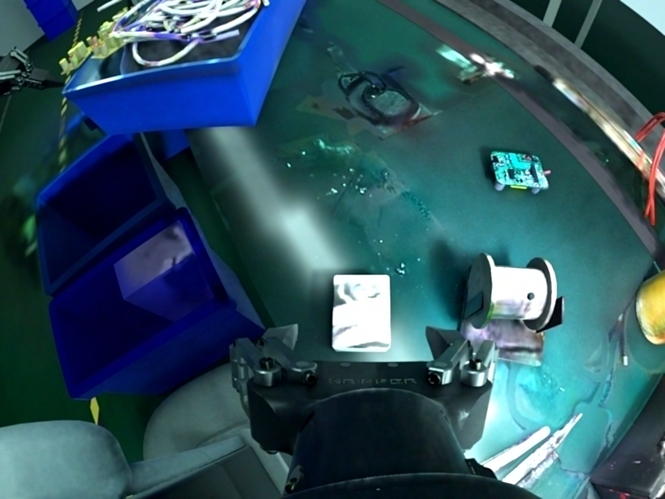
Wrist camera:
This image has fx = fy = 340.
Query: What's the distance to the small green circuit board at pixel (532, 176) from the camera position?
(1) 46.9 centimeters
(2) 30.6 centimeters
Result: (2) 30.6 centimeters
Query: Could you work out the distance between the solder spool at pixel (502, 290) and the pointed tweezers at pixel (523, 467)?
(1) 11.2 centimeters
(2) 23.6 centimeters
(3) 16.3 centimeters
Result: (3) 16.3 centimeters
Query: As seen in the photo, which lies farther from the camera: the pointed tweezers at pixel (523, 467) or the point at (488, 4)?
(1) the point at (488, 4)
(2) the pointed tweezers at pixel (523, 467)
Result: (1) the point at (488, 4)
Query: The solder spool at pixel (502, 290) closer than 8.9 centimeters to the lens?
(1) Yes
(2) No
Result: (2) No
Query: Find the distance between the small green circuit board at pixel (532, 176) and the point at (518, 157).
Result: 2.6 centimeters
